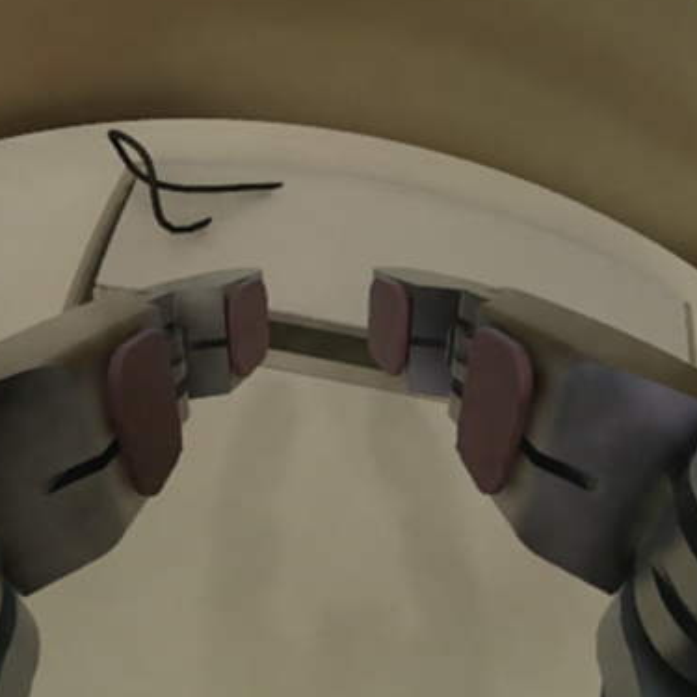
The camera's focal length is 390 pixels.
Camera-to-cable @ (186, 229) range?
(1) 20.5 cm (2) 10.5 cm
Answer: 1
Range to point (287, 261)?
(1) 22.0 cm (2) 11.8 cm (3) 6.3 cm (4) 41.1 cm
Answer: 1
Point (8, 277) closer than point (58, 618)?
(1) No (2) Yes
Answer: 1
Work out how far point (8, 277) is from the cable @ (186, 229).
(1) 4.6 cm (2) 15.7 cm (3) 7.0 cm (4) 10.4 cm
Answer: 2
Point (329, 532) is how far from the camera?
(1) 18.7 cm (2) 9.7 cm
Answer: 1
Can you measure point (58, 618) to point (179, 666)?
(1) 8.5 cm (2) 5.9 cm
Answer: 1
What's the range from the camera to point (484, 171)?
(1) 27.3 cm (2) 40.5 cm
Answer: 1
